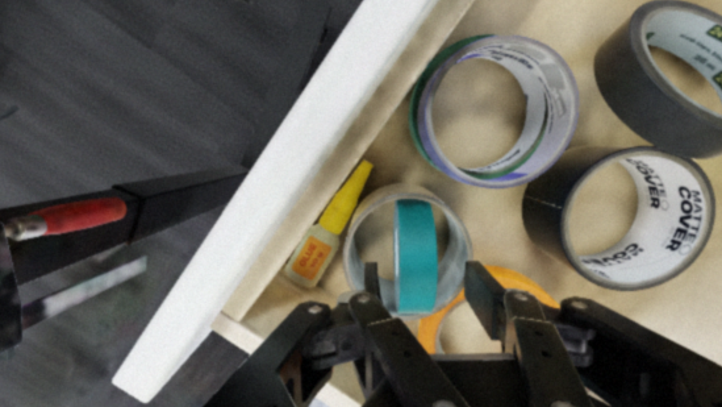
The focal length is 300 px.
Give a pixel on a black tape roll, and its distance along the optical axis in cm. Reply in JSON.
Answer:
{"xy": [667, 212], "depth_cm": 19.0}

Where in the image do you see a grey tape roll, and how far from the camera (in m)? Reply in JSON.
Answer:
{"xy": [649, 115], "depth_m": 0.151}

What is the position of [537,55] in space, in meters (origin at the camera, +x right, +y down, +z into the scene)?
(0.098, -0.083, 0.159)

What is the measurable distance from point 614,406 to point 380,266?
154 millimetres

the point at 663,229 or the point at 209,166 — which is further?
the point at 209,166

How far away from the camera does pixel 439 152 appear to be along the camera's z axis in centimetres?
16.7

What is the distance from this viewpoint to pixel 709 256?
0.723ft

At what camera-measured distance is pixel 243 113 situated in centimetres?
92.5

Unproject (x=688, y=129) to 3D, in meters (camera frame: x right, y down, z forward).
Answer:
(0.166, -0.038, 0.144)

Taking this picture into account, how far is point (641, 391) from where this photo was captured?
9.0 centimetres

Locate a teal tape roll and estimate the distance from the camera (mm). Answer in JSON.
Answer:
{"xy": [422, 243], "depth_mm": 158}

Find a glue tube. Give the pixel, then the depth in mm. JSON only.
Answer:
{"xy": [304, 269], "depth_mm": 221}

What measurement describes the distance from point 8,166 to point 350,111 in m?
1.455

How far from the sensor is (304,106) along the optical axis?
0.113 metres

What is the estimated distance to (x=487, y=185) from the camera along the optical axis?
0.168 meters

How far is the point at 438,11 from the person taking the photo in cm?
12.4

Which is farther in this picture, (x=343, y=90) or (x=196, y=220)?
(x=196, y=220)

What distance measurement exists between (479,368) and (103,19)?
1.291m

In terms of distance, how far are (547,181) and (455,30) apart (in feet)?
0.392

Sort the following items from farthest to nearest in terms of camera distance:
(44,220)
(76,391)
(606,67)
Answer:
(76,391)
(44,220)
(606,67)

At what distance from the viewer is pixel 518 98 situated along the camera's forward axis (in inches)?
8.05
